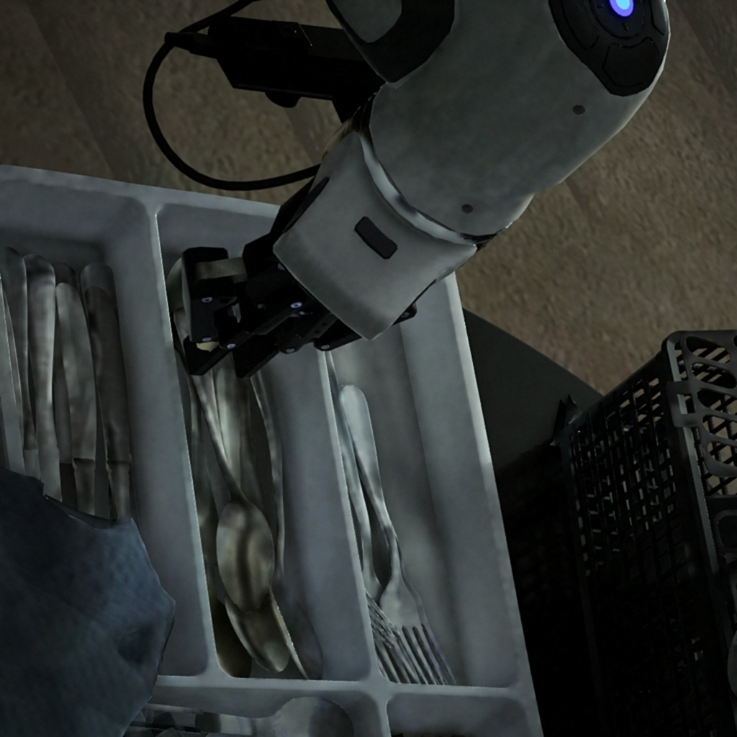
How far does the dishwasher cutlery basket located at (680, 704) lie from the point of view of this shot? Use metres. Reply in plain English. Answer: The distance from the camera to the dishwasher cutlery basket located at (680, 704) is 1.35 meters.
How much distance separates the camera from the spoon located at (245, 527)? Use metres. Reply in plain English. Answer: Looking through the camera, the spoon located at (245, 527) is about 1.33 meters away.
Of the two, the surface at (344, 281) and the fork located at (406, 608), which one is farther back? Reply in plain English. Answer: For the surface at (344, 281) versus the fork located at (406, 608), the deeper object is the fork located at (406, 608).
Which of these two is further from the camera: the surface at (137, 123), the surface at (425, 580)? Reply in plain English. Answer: Depth comparison of the surface at (137, 123) and the surface at (425, 580): the farther is the surface at (137, 123).
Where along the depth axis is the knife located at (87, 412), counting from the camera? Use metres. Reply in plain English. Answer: Measured from the camera, the knife located at (87, 412) is 1.33 meters away.
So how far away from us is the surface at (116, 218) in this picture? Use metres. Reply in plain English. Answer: In this image, the depth of the surface at (116, 218) is roughly 1.37 meters.
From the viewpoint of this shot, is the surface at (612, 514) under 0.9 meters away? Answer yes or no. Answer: No
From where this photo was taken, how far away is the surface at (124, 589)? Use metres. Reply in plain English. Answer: The surface at (124, 589) has a depth from the camera of 1.23 meters.
